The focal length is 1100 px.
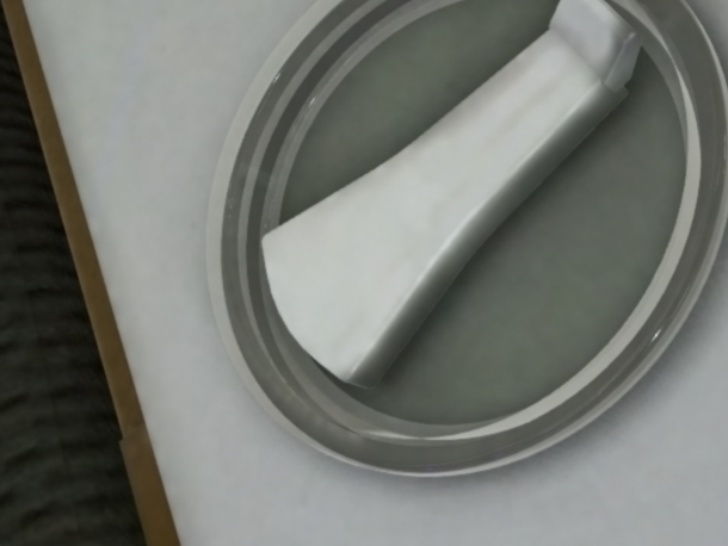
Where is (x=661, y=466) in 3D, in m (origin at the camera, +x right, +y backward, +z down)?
(0.041, -0.154, 0.026)

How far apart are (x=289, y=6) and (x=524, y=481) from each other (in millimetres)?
105

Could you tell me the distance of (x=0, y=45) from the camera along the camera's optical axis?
15.71 inches

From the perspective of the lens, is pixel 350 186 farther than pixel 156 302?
No

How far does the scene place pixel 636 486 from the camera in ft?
0.51

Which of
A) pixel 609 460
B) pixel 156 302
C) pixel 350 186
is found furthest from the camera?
pixel 156 302

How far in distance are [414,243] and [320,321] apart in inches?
0.80

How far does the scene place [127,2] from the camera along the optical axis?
0.24 metres

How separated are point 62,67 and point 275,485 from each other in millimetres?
119

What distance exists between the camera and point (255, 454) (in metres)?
0.19

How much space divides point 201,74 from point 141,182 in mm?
26

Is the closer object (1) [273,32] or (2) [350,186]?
(2) [350,186]

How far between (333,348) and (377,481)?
0.89 inches

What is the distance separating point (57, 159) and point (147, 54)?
85 mm

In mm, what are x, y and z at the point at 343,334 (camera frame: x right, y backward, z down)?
(-3, -176, 10)

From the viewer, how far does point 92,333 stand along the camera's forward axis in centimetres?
34.5

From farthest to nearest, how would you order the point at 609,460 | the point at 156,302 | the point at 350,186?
the point at 156,302
the point at 350,186
the point at 609,460

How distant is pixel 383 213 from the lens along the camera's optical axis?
17.7 centimetres

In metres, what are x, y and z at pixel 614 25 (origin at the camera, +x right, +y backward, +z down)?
(0.036, -0.158, -0.035)

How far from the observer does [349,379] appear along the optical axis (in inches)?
6.83

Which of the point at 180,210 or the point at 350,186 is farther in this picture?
the point at 180,210

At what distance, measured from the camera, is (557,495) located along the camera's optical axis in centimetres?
16.1

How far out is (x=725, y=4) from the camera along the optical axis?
0.545 ft
